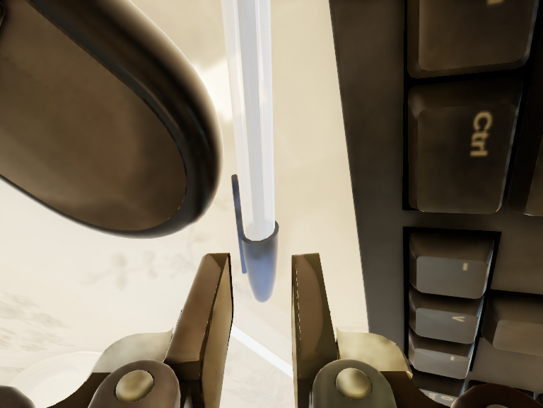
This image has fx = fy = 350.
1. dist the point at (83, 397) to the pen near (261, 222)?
approx 6 centimetres
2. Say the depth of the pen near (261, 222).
10 centimetres.
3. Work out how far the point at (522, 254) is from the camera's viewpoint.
About 7 centimetres from the camera.
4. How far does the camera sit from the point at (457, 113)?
Somewhere near 6 centimetres.
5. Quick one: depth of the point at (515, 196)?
6 centimetres or so.
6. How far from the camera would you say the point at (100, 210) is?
Looks like 8 centimetres.
